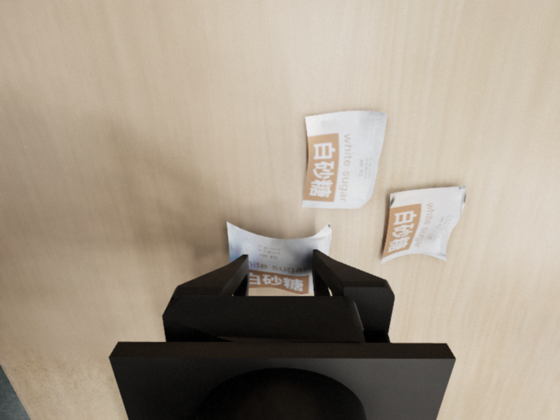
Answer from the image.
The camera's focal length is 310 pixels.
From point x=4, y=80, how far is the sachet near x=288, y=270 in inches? 7.4 inches
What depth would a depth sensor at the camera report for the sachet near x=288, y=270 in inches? 7.5 inches
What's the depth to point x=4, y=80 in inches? 6.5 inches
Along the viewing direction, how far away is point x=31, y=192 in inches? 7.4 inches
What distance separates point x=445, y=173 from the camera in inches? 8.1 inches
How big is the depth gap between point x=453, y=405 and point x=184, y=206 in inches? 4.1 inches
